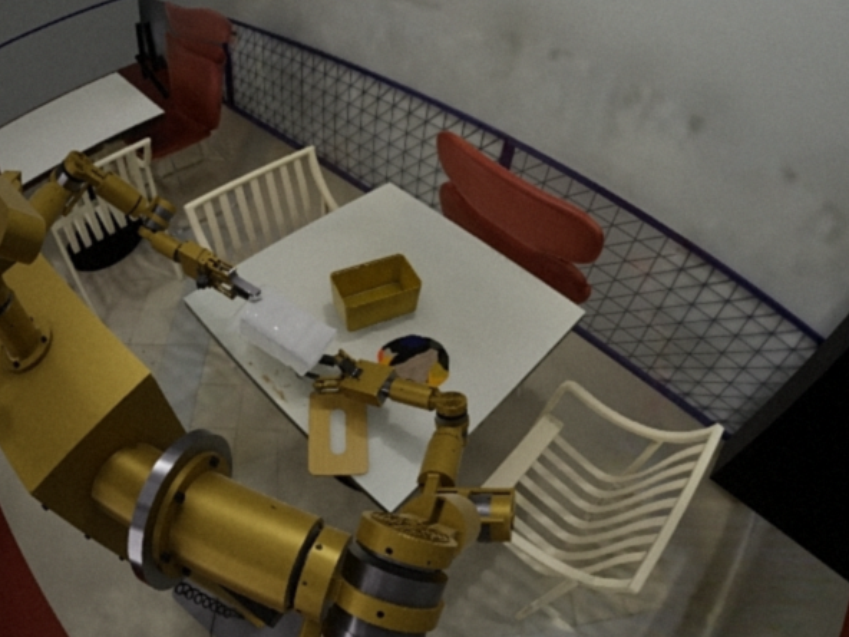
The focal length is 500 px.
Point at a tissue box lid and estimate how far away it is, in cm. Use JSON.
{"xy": [333, 462], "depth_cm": 100.3}
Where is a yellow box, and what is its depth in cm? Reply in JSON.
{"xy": [364, 307], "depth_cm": 117.2}
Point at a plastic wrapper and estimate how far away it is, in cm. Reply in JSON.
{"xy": [264, 314], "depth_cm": 100.3}
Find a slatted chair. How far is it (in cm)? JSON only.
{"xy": [534, 439], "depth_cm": 151.2}
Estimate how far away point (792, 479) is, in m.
1.691
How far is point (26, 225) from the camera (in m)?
0.282
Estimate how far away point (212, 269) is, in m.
0.994
